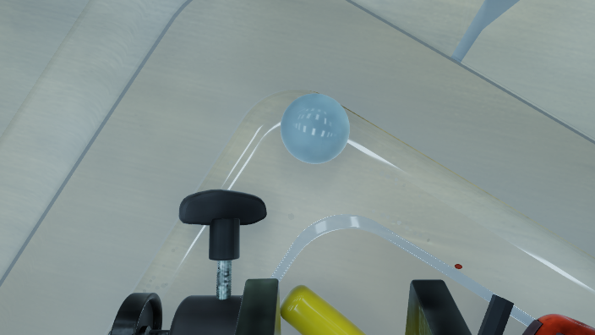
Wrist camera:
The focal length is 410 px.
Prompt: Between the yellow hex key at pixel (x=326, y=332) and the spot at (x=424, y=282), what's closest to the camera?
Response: the spot at (x=424, y=282)

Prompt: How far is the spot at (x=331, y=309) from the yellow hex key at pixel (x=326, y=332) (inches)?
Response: around 0.3 inches

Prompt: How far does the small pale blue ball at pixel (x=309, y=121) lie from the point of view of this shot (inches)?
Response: around 5.1 inches

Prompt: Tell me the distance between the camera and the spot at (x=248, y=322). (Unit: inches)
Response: around 3.0 inches

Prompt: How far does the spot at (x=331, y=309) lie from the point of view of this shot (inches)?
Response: around 5.6 inches

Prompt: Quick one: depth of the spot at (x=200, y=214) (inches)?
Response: around 5.5 inches

